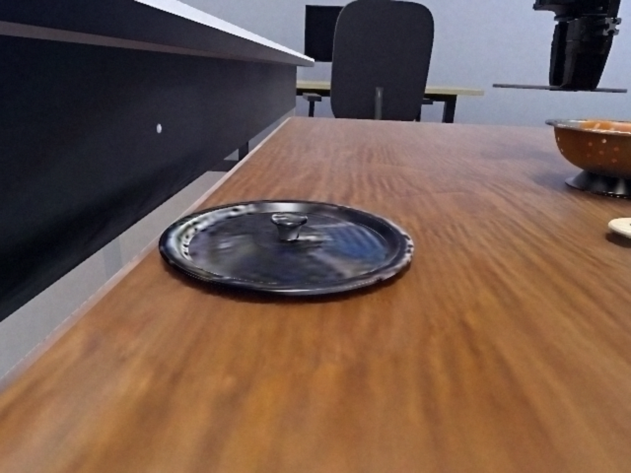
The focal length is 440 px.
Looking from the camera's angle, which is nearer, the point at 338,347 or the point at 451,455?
the point at 451,455

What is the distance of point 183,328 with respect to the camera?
11.9cm

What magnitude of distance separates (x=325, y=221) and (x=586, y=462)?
0.453 ft

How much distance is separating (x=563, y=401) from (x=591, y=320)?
44 mm

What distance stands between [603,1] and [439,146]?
6.64 inches

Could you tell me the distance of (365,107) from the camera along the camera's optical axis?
2.142 metres

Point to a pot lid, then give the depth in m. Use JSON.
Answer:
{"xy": [329, 249], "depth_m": 0.168}

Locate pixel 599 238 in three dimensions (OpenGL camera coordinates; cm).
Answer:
(12.8, -0.1, -19.9)

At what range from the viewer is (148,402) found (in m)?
0.093

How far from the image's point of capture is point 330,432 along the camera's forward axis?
87mm

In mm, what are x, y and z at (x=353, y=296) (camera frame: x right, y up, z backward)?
(12, -19, -140)

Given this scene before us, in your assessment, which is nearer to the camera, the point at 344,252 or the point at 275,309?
the point at 275,309

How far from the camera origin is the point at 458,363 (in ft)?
0.359

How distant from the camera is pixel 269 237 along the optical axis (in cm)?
17.5

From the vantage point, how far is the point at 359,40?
1.989 meters

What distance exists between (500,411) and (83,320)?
10.7 cm

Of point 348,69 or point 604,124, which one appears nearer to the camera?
point 604,124

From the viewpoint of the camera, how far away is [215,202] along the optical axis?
23.1 centimetres
